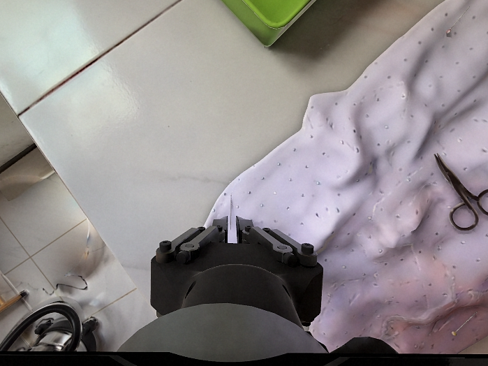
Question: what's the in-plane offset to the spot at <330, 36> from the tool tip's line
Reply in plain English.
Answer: Adjust 0.108 m right and 0.197 m up.

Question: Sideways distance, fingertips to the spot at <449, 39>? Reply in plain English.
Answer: That's 0.226 m right.

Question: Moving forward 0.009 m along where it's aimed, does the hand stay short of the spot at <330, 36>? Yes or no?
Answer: yes

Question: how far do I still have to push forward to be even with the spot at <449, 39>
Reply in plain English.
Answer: It's 0.010 m.

